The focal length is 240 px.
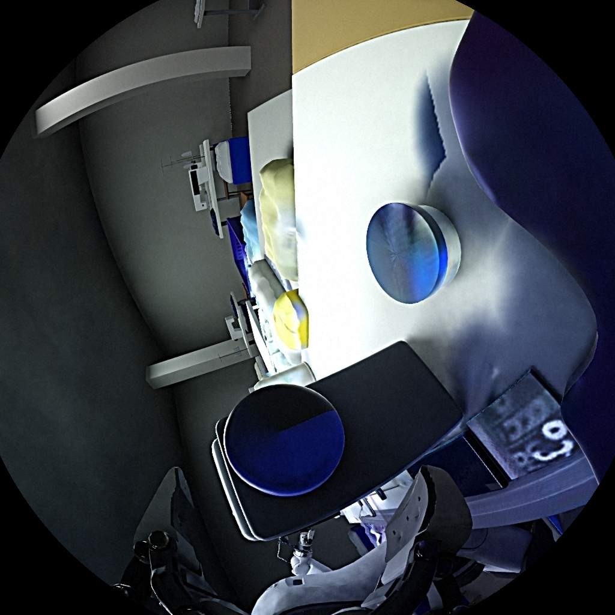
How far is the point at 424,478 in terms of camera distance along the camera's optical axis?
2.42 inches

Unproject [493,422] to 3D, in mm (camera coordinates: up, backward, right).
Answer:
(-93, -132, 150)

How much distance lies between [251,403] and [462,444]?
19.6cm

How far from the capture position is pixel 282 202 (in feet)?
1.267

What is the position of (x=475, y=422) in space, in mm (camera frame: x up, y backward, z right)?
(-99, -150, 146)

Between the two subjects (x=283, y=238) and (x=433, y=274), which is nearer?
(x=433, y=274)

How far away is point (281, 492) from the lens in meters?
0.097

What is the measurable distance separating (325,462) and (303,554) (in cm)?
106.9

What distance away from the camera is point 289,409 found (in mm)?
131

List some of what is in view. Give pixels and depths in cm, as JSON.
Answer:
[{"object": "sewing machine handwheel", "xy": [299, 452], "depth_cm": 11.1}, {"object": "yellow block", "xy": [290, 323], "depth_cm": 48.6}, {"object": "dark square tile", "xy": [528, 447], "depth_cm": 9.7}]

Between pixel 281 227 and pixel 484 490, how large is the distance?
1.585 feet

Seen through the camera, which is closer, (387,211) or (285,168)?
(387,211)

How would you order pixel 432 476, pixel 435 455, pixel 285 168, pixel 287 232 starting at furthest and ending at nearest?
pixel 287 232
pixel 285 168
pixel 435 455
pixel 432 476

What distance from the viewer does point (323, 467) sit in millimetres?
105

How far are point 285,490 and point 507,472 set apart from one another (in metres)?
0.191

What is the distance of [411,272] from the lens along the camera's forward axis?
5.99 inches

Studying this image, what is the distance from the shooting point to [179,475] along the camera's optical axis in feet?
0.260

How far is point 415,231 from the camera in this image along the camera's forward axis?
0.445 feet
